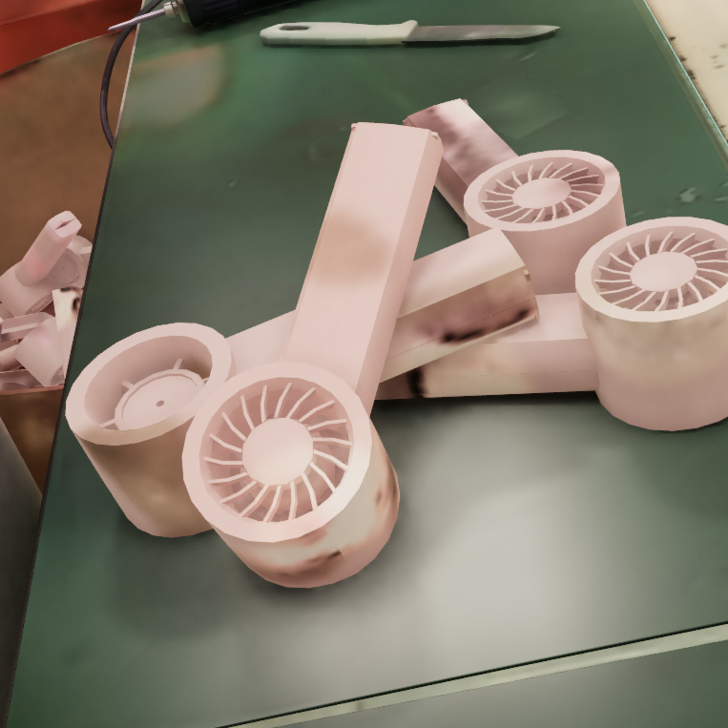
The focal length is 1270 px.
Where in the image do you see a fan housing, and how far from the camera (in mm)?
(301,497), 394 mm

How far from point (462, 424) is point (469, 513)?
46mm

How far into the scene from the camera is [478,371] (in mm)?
457

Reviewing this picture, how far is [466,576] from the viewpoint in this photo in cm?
40.7

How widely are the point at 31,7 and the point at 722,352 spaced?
1.57 metres

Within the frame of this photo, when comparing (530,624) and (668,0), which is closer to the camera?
(530,624)

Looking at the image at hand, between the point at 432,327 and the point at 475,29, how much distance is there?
12.60 inches

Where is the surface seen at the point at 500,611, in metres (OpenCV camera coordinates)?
(0.043, 0.077, 0.394)

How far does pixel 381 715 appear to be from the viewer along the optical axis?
374 millimetres

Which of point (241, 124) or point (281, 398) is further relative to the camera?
point (241, 124)

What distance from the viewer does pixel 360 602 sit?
1.342 ft

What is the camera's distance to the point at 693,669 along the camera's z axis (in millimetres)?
362

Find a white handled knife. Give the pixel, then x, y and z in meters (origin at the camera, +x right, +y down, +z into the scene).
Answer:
[373, 38], at (0.006, -0.184, 0.721)

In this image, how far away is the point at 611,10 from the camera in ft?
2.29

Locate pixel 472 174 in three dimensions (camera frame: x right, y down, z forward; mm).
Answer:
(47, -81, 542)

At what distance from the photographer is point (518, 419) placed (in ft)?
1.51

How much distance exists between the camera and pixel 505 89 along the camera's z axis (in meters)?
0.65

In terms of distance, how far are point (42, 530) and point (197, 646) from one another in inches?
3.66
